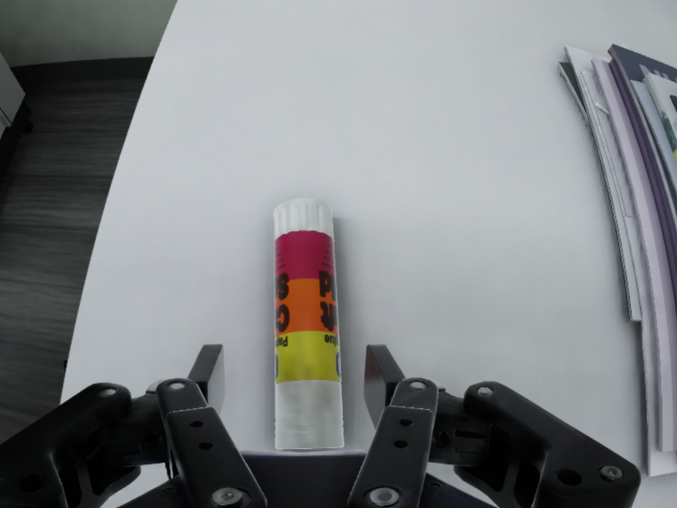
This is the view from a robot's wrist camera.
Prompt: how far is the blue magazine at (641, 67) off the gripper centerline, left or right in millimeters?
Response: right: 262mm

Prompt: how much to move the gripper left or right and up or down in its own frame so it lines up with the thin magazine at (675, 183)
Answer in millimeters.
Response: right: 237mm and up: 78mm

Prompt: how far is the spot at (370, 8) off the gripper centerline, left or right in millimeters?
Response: right: 64mm

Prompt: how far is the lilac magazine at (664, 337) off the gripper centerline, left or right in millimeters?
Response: right: 205mm

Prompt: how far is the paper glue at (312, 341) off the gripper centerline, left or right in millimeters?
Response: right: 8mm

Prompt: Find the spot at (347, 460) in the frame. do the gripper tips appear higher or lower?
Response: higher

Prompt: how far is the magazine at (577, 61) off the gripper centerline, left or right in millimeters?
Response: right: 225mm

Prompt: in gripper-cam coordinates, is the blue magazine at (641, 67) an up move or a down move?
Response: up

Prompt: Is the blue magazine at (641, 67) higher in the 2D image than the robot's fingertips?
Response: yes

